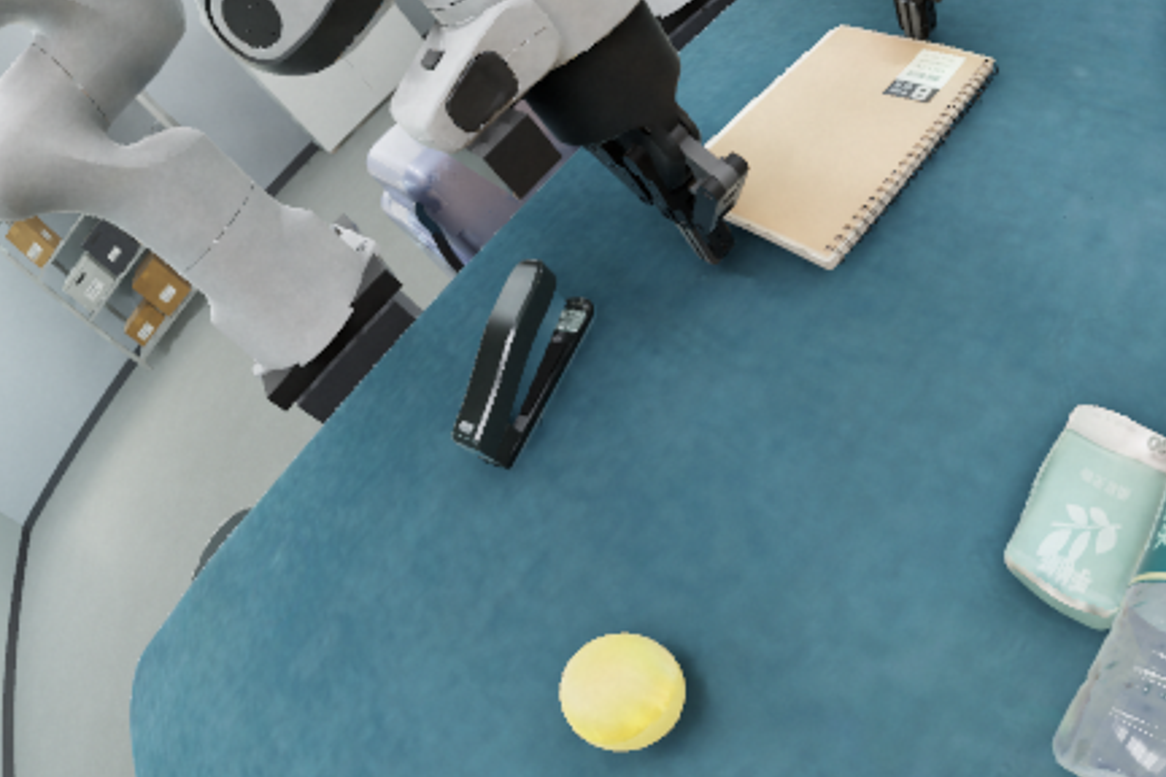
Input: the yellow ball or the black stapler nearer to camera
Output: The yellow ball.
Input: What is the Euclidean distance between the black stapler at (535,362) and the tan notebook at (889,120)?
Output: 0.277 m.
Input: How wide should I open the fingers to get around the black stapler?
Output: 0.055 m.
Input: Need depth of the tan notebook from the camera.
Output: 0.360 m.
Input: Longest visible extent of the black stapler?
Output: 0.111 m.
